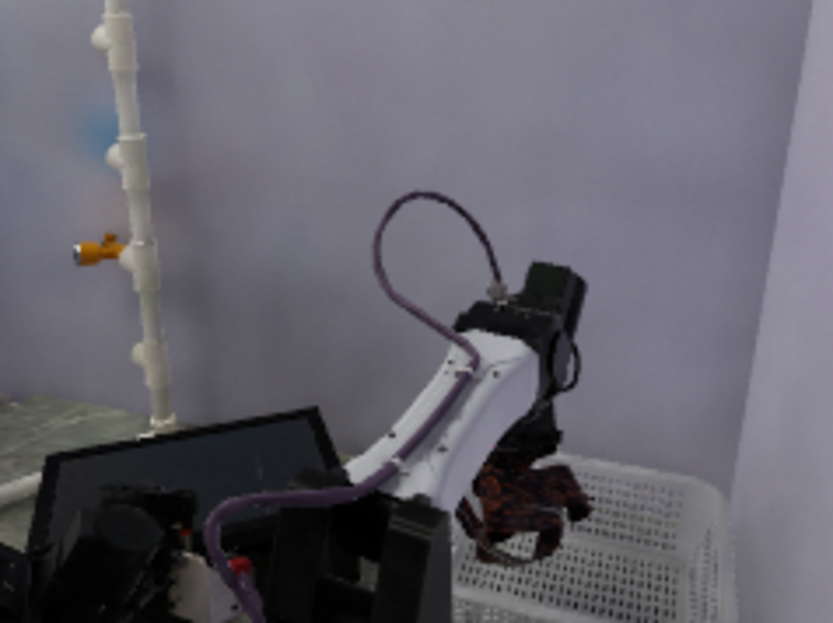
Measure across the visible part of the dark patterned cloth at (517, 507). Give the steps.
Physical size ~ 13.8 cm
Edge pixels: (469, 538), (573, 473)
Size in pixels = sqrt((573 - 469)**2 + (538 - 473)**2) = 123 px
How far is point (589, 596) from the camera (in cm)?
92.8
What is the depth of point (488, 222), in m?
1.005
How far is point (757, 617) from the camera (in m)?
0.782
